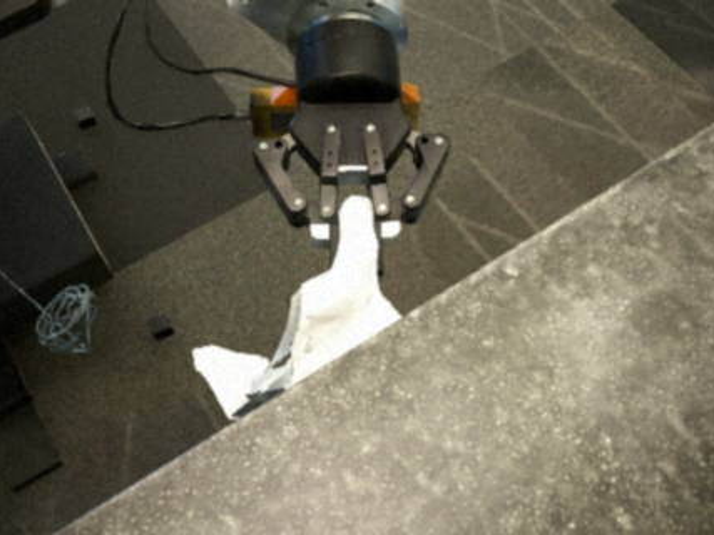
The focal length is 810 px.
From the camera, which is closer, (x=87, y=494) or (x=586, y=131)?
(x=87, y=494)

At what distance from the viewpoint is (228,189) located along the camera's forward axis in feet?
4.86

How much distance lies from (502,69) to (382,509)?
4.494 feet

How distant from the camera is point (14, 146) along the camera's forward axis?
1.40m

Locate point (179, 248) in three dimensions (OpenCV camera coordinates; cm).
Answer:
(-31.2, -3.4, 142.6)

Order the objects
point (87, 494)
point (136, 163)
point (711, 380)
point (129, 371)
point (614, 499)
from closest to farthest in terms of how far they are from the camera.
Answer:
point (614, 499), point (711, 380), point (87, 494), point (129, 371), point (136, 163)

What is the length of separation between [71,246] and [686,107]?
115.4 centimetres

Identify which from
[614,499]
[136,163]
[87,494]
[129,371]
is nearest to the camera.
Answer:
[614,499]

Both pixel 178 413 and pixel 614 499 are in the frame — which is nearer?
pixel 614 499

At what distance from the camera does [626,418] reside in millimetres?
375

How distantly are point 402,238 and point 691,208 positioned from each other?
1.00m

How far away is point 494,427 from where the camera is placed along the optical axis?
37.5cm

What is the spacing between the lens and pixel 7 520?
1210 mm

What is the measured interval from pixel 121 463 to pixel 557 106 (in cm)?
101.8

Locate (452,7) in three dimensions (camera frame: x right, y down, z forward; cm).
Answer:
(20.0, -54.6, 168.9)

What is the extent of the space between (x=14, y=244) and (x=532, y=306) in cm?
110.6

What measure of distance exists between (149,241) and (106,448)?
37.2 cm

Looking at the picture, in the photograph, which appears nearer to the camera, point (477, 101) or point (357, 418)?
point (357, 418)

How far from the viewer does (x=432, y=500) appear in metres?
0.36

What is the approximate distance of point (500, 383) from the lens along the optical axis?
0.39m

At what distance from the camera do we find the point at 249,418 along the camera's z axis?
381 mm

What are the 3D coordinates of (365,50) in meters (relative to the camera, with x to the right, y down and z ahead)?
(0.006, -0.144, 0.536)

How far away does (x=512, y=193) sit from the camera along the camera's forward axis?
1463mm
